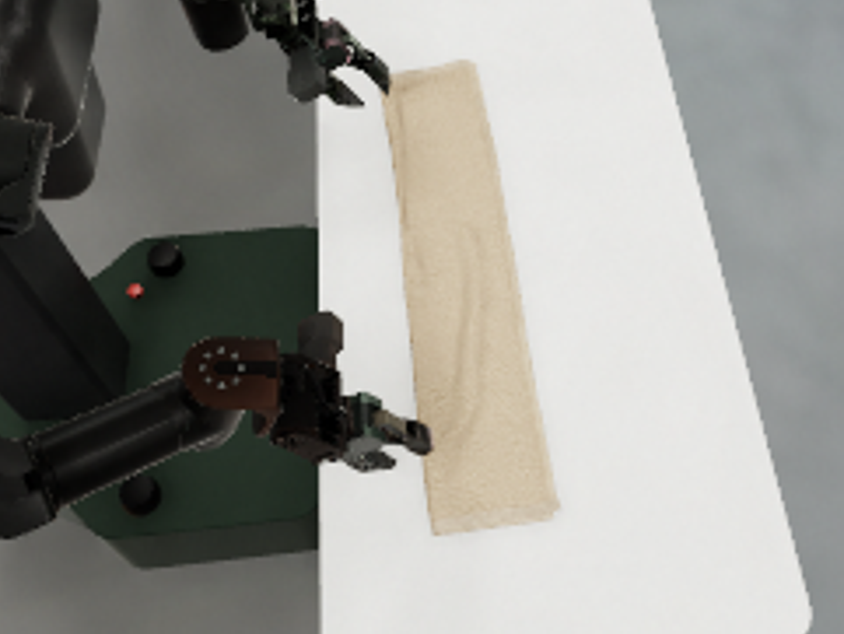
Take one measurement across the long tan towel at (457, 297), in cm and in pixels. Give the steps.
Real size ~ 16.7 cm
Endpoints: (406, 307), (519, 287)
Apparent size = sqrt((519 - 406)**2 + (307 - 287)**2) = 115 px
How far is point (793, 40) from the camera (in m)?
2.925
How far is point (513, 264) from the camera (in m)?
1.541
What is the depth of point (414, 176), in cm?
163.1
